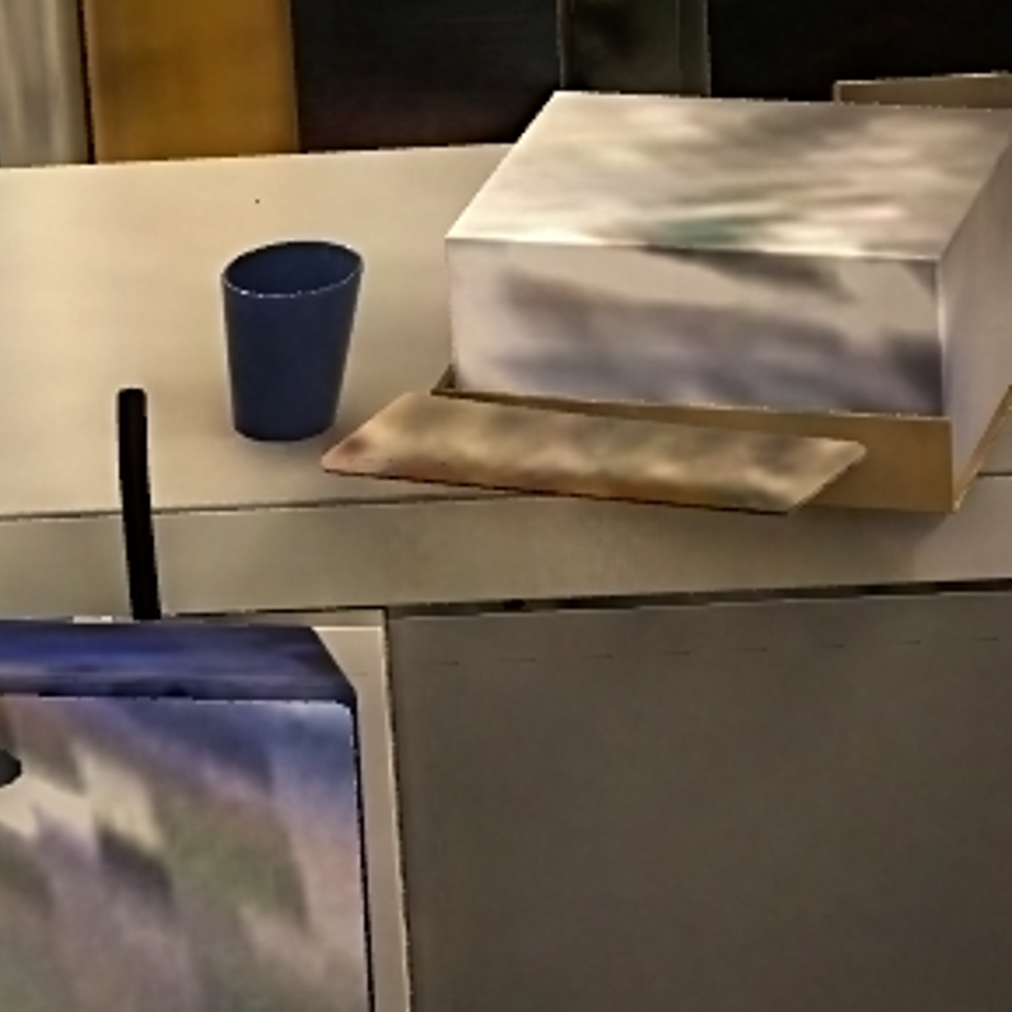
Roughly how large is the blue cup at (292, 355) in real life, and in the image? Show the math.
Actual span ≈ 10.2 cm
Opposite edges: (292, 241), (292, 441)
Apparent span = 441 - 241 = 200 px
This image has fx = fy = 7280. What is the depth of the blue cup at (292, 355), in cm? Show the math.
Depth = focal length · actual span / apparent span = 7280 · 10.2 / 200 = 371.3 cm
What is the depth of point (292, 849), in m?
3.371
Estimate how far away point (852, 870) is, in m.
3.512
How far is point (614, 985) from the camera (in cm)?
354.7
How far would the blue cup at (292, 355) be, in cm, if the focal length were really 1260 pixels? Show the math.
Depth = focal length · actual span / apparent span = 1260 · 10.2 / 200 = 64.3 cm
